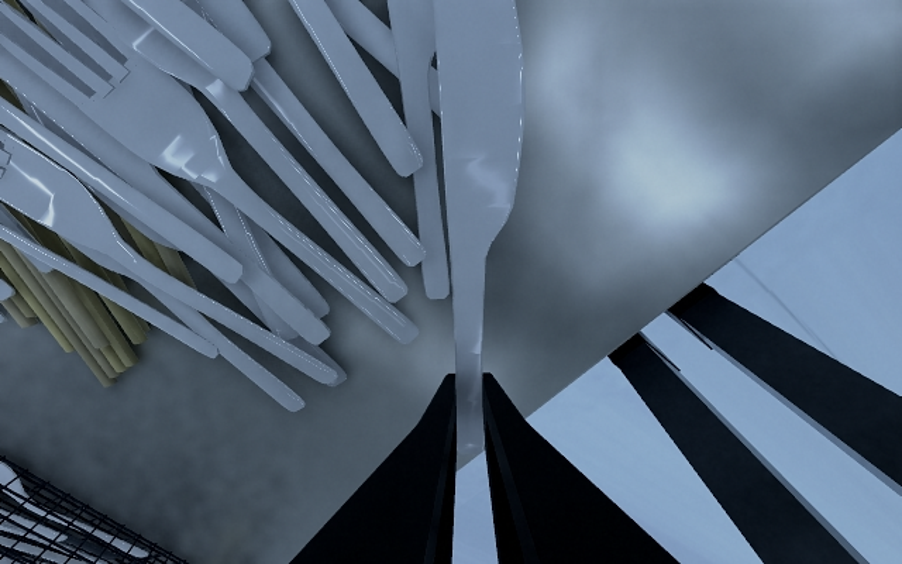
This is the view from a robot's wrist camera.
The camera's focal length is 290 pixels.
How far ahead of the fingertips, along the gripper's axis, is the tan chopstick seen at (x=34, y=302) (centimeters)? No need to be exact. 3 cm.
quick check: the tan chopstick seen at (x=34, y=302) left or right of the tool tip Left.
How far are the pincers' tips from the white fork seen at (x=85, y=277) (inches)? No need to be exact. 6 in.
